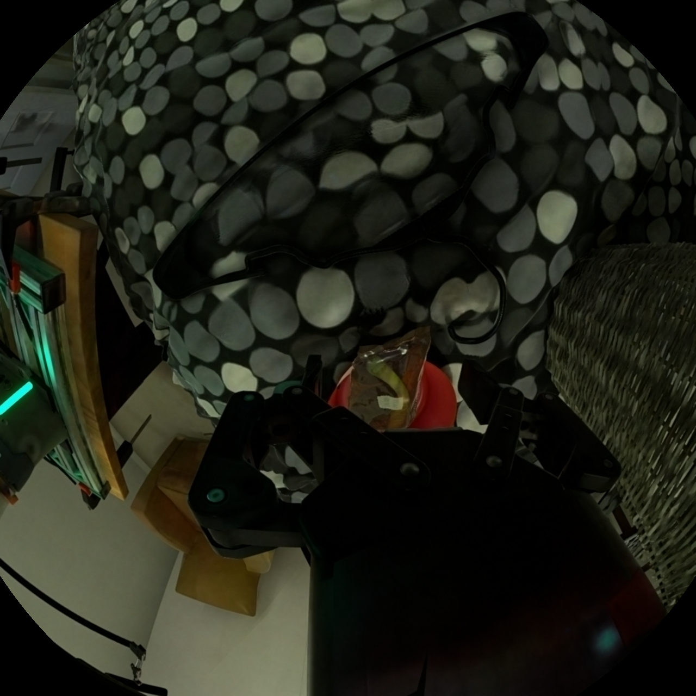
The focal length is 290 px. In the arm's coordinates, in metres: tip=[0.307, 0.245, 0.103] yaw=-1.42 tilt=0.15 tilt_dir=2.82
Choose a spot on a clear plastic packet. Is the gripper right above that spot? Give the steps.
Clear plastic packet: at (392, 381)
Spot straight below the gripper: (388, 347)
Gap right in the picture ≈ 0.007 m
Gap up in the picture ≈ -0.030 m
Picture right, in the arm's axes = (cos(yaw), sin(yaw)) = (cos(-1.42), sin(-1.42)) = (0.150, -0.989)
Picture up, in the arm's axes = (-sin(yaw), cos(yaw)) = (0.989, 0.150)
Move = gap right × picture right + gap up × picture up = 0.007 × (0.150, -0.989) + (-0.030) × (0.989, 0.150) = (-0.029, -0.011) m
New position = tip + move = (0.307, 0.245) + (-0.029, -0.011) = (0.278, 0.234) m
Length of the move = √((-0.029)² + (-0.011)²) = 0.031 m
Lined up (within 0.02 m)? 0.031 ≥ 0.02, so no
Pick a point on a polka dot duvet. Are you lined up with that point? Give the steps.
Polka dot duvet: at (82, 165)
Spot straight below the gripper: (388, 347)
Gap right in the picture ≈ -0.334 m
Gap up in the picture ≈ 0.165 m
Picture right, in the arm's axes = (cos(yaw), sin(yaw)) = (cos(-1.42), sin(-1.42)) = (0.150, -0.989)
Picture up, in the arm's axes = (-sin(yaw), cos(yaw)) = (0.989, 0.150)
Move = gap right × picture right + gap up × picture up = -0.334 × (0.150, -0.989) + 0.165 × (0.989, 0.150) = (0.113, 0.355) m
New position = tip + move = (0.307, 0.245) + (0.113, 0.355) = (0.420, 0.600) m
Length of the move = √(0.113² + 0.355²) = 0.373 m
Lined up (within 0.02 m)? 0.373 ≥ 0.02, so no
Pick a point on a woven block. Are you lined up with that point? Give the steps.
Woven block: at (579, 278)
Spot straight below the gripper: (388, 347)
Gap right in the picture ≈ 0.186 m
Gap up in the picture ≈ 0.057 m
Picture right, in the arm's axes = (cos(yaw), sin(yaw)) = (cos(-1.42), sin(-1.42)) = (0.150, -0.989)
Picture up, in the arm's axes = (-sin(yaw), cos(yaw)) = (0.989, 0.150)
Move = gap right × picture right + gap up × picture up = 0.186 × (0.150, -0.989) + 0.057 × (0.989, 0.150) = (0.084, -0.175) m
New position = tip + move = (0.307, 0.245) + (0.084, -0.175) = (0.391, 0.070) m
Length of the move = √(0.084² + (-0.175)²) = 0.194 m
Lined up (within 0.02 m)? 0.194 ≥ 0.02, so no
